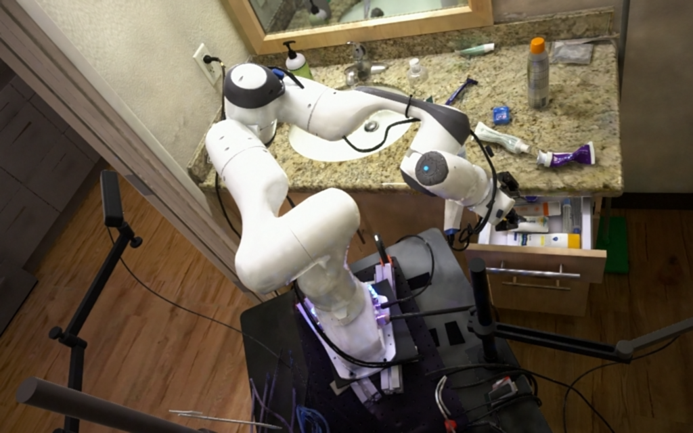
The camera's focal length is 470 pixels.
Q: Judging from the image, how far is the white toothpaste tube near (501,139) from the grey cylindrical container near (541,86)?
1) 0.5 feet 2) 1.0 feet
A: 1
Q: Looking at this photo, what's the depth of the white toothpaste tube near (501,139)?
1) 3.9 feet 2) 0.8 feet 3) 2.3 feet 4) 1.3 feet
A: 1
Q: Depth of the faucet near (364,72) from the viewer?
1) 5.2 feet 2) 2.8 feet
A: 1
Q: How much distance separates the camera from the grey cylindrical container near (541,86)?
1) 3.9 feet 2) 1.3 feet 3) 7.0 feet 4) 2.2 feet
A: 1
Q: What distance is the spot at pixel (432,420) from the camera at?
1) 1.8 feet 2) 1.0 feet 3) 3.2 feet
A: 3
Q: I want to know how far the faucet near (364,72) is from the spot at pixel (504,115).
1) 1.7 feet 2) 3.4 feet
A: 1
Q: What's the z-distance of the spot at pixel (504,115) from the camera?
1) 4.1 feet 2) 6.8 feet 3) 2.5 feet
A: 1
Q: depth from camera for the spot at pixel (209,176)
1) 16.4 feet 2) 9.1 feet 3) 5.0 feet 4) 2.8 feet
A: 3
